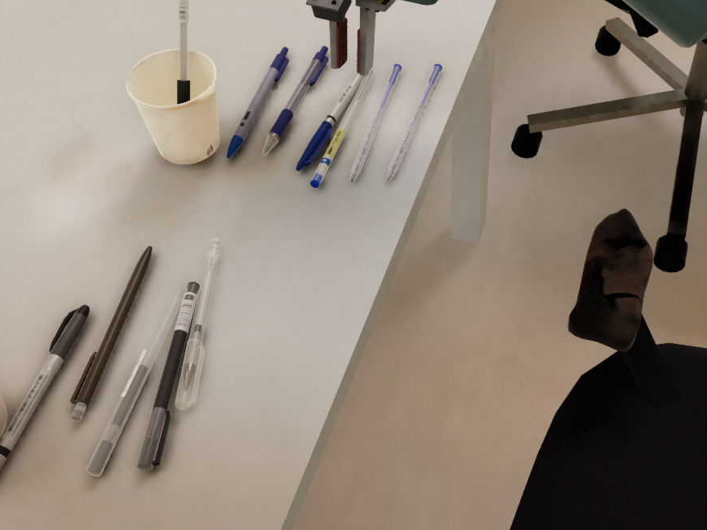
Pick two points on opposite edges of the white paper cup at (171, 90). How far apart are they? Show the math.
Real size ≈ 9.1 cm
Edges: (169, 49), (175, 163)
Apparent size = √((175 − 169)² + (163 − 49)²) = 114 px
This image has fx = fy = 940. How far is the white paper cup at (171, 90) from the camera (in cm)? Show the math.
Distance from the camera = focal length × real size / apparent size = 940 × 9.1 / 114 = 75.0 cm
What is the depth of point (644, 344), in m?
0.926
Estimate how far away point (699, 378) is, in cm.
92.8
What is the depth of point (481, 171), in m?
1.517
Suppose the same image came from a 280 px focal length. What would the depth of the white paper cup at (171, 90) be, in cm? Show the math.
Distance from the camera = focal length × real size / apparent size = 280 × 9.1 / 114 = 22.4 cm
